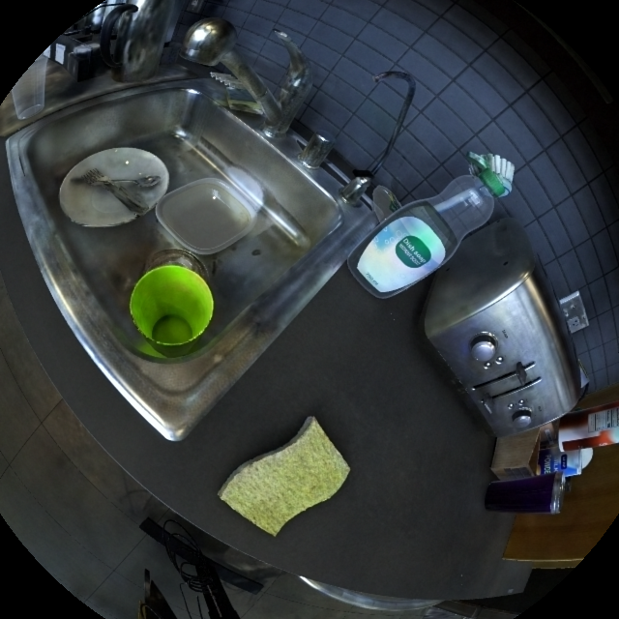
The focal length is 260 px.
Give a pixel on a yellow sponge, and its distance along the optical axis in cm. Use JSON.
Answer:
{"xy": [294, 476], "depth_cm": 19.1}

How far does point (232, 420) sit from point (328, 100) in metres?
0.585

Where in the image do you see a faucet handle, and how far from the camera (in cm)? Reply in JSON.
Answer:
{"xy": [299, 62], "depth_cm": 25.7}

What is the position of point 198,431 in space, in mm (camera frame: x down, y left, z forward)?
(103, 93, 184)

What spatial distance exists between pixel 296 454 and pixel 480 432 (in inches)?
15.52

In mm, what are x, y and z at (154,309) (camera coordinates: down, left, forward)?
(1, 196, 282)

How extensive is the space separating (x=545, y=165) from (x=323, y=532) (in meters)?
0.636

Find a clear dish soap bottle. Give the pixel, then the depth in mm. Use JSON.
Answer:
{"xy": [376, 257], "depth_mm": 303}

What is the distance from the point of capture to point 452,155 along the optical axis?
36.5cm

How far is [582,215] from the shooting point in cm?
25.7

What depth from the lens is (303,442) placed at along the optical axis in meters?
0.209

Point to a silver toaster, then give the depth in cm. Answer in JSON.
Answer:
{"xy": [528, 377], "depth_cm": 25.3}

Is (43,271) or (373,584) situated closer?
(43,271)

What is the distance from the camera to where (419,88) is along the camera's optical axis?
310mm

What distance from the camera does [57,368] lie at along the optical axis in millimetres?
137

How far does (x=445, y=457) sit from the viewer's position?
30.6cm

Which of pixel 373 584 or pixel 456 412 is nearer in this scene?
pixel 373 584

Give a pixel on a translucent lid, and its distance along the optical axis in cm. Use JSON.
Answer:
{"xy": [202, 217], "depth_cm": 38.5}

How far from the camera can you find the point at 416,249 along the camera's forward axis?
26.5cm

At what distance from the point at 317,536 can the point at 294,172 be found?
0.517m

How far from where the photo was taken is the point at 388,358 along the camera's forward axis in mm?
321

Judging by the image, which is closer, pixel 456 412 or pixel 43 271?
pixel 43 271
